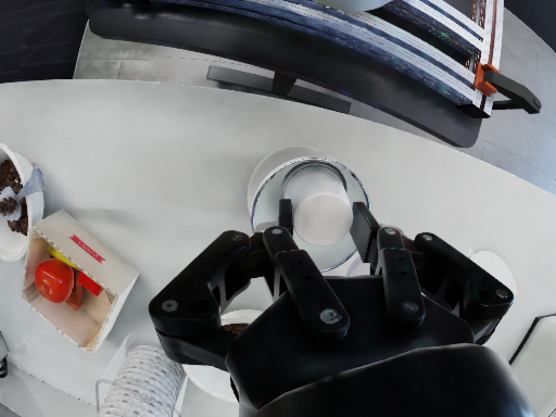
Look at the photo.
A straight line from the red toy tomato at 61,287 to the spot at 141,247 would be 115 mm long.
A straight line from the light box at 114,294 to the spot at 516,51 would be 2057 mm long.
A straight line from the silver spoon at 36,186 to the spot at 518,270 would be 675 mm long.
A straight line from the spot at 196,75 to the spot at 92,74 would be 522 mm long.
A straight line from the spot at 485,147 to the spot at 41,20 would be 2508 mm long.
